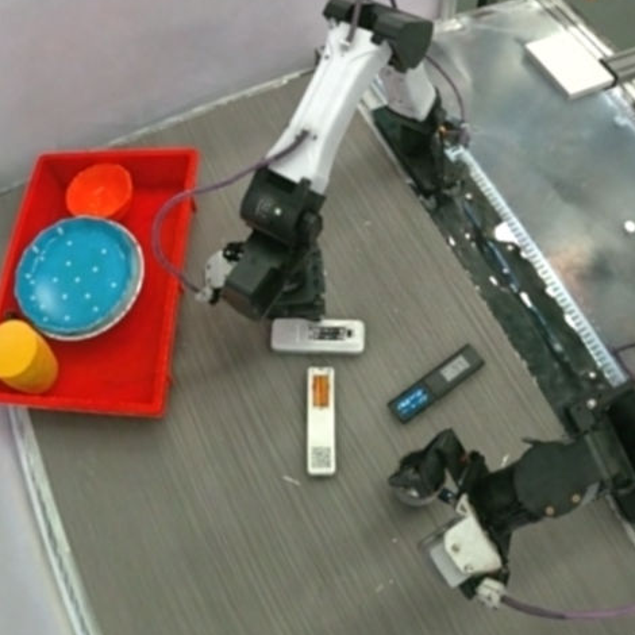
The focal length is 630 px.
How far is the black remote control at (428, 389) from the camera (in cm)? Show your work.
True size ≈ 15.2 cm
Opposite edges: (394, 415), (478, 353)
Size in pixels = √((478 − 394)² + (415 − 353)²) = 104 px
Distance from the camera = focal length × true size / size in pixels = 630 × 15.2 / 104 = 92.1 cm
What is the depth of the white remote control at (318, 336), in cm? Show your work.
True size ≈ 13.3 cm
Opposite edges: (271, 335), (364, 337)
Size in pixels = √((364 − 271)² + (337 − 335)²) = 93 px
Distance from the camera = focal length × true size / size in pixels = 630 × 13.3 / 93 = 90.1 cm
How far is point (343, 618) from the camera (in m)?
0.72
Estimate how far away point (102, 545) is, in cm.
75.2
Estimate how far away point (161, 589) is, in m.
0.73
